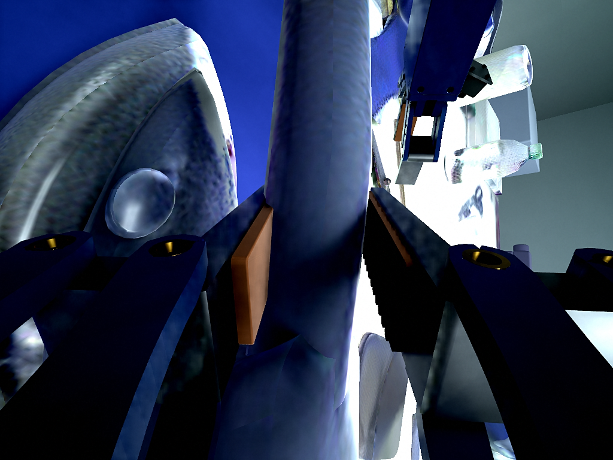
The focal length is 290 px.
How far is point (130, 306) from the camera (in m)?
0.030
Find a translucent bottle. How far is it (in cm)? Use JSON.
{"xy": [509, 154], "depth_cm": 59.6}
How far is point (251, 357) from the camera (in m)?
0.071
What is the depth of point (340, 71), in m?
0.085
